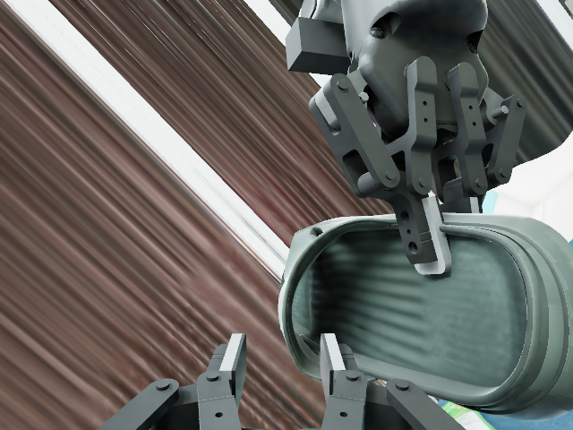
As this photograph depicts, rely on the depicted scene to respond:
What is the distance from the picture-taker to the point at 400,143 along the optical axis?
197 mm

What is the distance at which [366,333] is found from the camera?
0.855 ft

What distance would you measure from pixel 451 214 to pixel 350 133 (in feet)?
0.224

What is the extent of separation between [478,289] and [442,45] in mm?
131

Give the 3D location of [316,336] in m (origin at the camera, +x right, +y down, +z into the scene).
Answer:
(0.025, 0.102, 0.328)

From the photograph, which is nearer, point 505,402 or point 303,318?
point 505,402

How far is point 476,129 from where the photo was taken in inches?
7.90

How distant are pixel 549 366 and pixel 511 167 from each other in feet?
0.379

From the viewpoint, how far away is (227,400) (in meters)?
0.132

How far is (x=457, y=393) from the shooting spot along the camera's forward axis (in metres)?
0.165

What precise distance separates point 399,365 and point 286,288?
7.9cm

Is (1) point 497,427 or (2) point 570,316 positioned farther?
(1) point 497,427

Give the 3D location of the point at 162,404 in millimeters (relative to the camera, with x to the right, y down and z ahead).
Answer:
(-44, 68, 139)

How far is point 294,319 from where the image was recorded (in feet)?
1.197

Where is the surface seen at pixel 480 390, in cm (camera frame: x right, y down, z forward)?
(8.1, 7.3, 16.2)

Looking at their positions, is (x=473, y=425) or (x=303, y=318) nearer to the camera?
(x=303, y=318)

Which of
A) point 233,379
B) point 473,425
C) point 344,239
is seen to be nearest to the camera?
point 233,379

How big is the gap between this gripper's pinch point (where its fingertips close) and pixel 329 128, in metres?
0.117

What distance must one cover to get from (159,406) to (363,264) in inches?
6.60

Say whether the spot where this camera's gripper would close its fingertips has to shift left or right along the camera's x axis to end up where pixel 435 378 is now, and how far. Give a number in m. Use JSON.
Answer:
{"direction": "right", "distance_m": 0.075}

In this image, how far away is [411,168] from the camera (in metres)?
0.188

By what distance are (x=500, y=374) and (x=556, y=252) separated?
0.177 feet

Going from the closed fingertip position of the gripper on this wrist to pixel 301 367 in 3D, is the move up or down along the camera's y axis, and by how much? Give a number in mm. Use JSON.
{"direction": "down", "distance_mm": 22}

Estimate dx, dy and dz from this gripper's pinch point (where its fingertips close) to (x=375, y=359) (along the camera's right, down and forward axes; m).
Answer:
(0.057, 0.019, 0.048)

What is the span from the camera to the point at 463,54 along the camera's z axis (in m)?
0.216

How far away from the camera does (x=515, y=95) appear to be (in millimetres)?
223

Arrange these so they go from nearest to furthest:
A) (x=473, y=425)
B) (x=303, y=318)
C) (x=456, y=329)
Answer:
(x=456, y=329) → (x=303, y=318) → (x=473, y=425)
